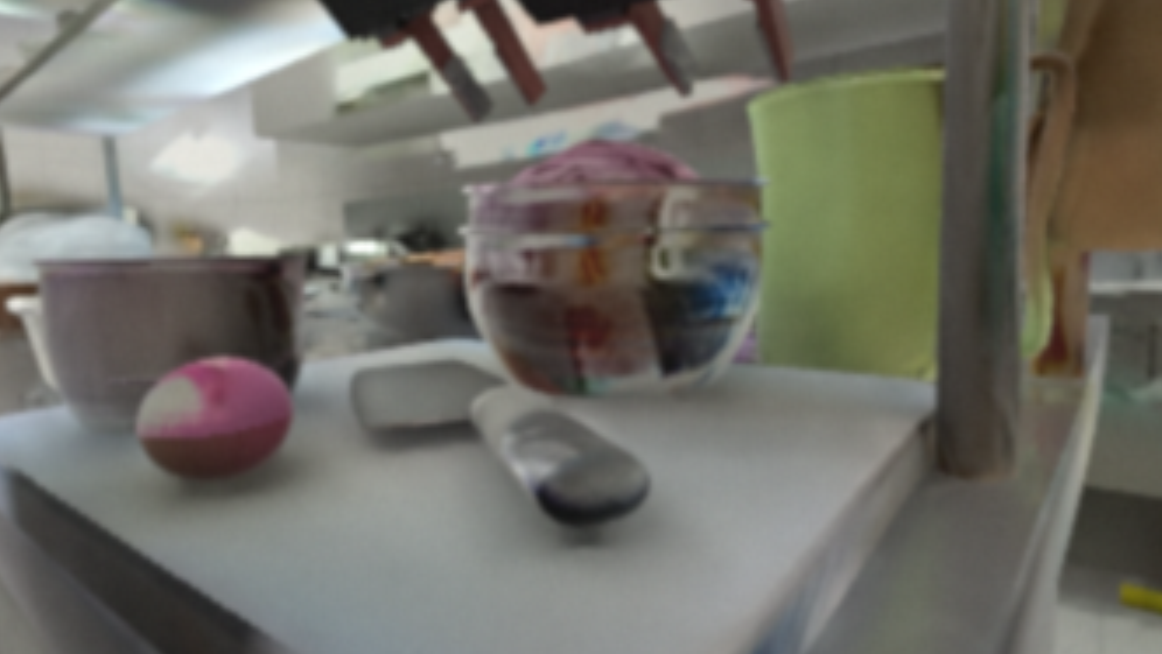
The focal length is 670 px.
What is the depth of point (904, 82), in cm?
40.0
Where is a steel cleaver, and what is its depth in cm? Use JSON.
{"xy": [596, 498], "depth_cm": 17.7}
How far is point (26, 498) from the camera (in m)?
0.25
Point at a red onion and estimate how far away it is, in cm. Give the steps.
Position in the image: (250, 414)
Edge pixels: (200, 360), (230, 479)
Size in pixels = √((230 − 200)² + (479 − 360)²) = 123 px
Actual size ≈ 4.3 cm
Depth = focal length × actual size / size in pixels = 670 × 4.3 / 123 = 23.4 cm
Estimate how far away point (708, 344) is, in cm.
34.1
